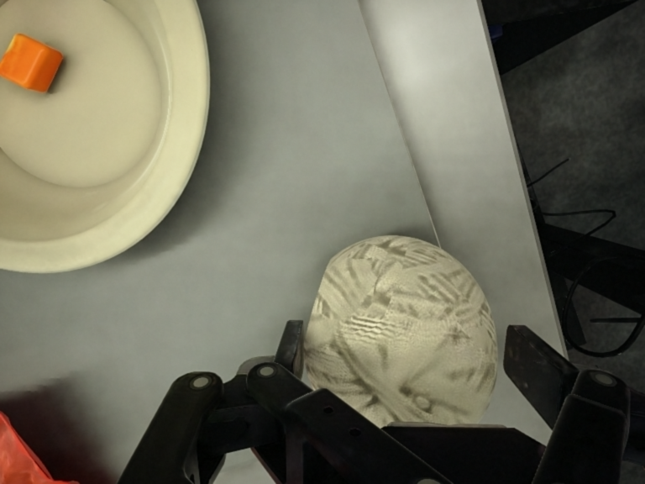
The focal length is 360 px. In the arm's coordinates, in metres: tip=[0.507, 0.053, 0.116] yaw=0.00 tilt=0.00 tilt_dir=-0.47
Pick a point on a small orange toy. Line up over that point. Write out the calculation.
Small orange toy: pixel (20, 61)
Where the gripper would land: (388, 309)
Offset right in the image ~ -0.167 m
Offset up in the image ~ 0.120 m
Image right, in the arm's axes = (cos(yaw), sin(yaw)) = (cos(0.00), sin(0.00)) = (1.000, 0.000)
Image up, in the arm's axes = (-sin(yaw), cos(yaw)) = (0.000, 1.000)
Move = offset right * image right + offset up * image up = -0.167 * (1.000, 0.000) + 0.120 * (0.000, 1.000) = (-0.167, 0.120) m
Target = tip + move = (0.507, 0.053) + (-0.167, 0.120) = (0.340, 0.173) m
Distance to move = sqrt((-0.167)**2 + 0.120**2) = 0.206 m
Lined up already (within 0.02 m)? 0.206 >= 0.02, so no
